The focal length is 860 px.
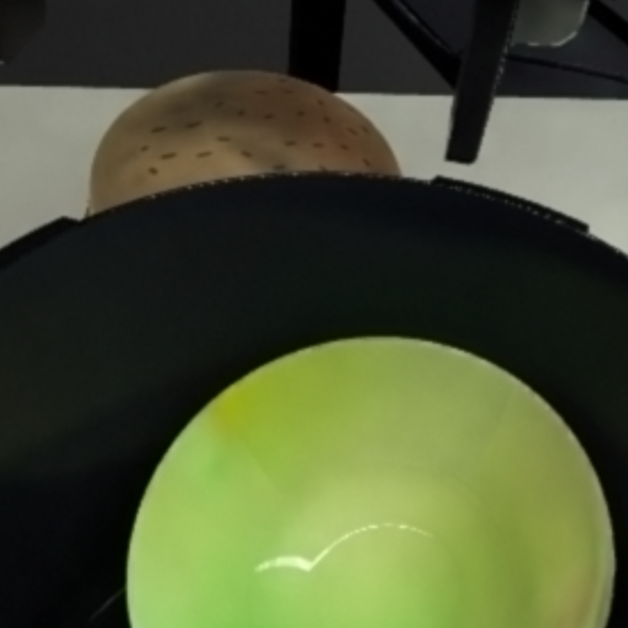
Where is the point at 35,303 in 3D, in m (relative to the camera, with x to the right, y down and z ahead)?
(-0.040, -0.001, 0.136)

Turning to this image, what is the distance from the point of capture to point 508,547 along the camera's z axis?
0.17m

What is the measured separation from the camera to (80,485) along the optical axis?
0.16 meters

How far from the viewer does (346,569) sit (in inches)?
6.99

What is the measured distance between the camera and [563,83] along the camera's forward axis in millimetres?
463

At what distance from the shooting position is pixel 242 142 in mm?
180

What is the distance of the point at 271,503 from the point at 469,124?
0.09 meters

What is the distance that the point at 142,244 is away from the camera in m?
0.15

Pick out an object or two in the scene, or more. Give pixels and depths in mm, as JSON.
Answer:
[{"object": "light green bowl", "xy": [365, 485], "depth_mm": 183}]

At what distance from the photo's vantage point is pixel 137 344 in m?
0.16

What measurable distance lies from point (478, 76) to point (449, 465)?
7.9cm

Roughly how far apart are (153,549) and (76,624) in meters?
0.03

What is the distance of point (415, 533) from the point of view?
7.08 inches

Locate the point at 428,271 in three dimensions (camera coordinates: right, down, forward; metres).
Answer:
(0.022, -0.008, 0.159)

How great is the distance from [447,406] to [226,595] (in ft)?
0.18
